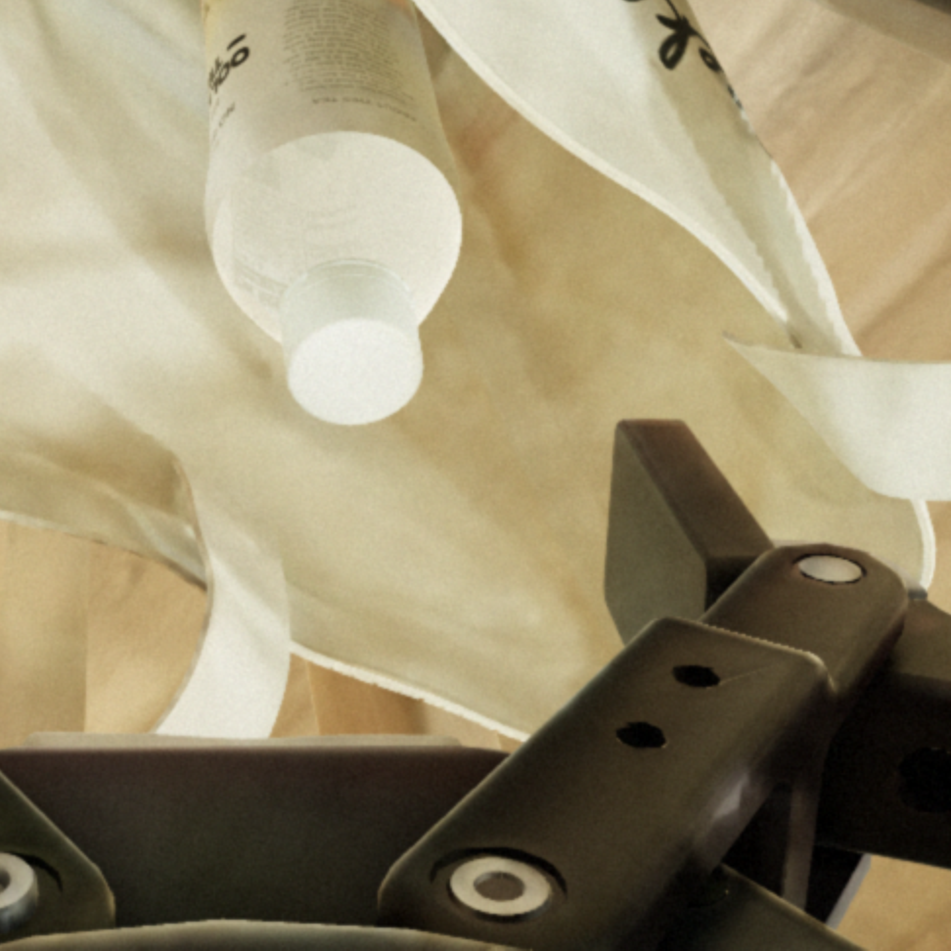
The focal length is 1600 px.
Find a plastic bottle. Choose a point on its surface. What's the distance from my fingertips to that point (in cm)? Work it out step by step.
Where the fingertips would meet: at (244, 472), depth ≈ 18.2 cm
Plastic bottle: at (308, 14), depth ≈ 42.4 cm
Forward = object depth - fingertip depth = 42.4 - 18.2 = 24.2 cm
Right of the fingertips ≈ 1.7 cm
Down from the fingertips ≈ -10.9 cm
Total distance = √(forward² + right² + down²) = √(24.2² + 1.7² + (-10.9)²) = 26.6 cm
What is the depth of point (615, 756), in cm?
9.2
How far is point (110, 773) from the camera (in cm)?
10.2
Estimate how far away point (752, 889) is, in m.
0.091
